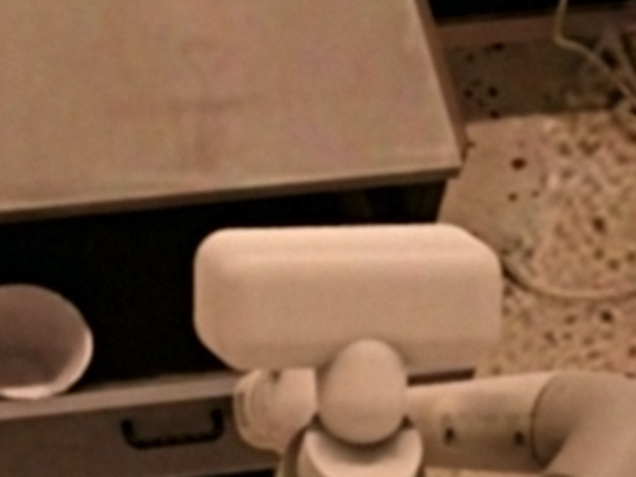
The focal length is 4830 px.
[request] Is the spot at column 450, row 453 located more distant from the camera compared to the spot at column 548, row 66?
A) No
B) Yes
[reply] A
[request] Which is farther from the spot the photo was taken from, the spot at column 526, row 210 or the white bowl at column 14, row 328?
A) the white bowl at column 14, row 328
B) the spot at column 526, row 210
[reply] B
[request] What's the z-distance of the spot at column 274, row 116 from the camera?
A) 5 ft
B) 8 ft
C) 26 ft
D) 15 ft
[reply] D
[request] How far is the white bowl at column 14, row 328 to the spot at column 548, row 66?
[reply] 4 ft
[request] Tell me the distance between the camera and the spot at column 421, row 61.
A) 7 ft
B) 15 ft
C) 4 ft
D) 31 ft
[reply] B
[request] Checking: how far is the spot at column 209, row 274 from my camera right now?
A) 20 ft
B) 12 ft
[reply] B
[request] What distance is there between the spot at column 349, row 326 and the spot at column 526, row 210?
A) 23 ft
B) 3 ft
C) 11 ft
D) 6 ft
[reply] D
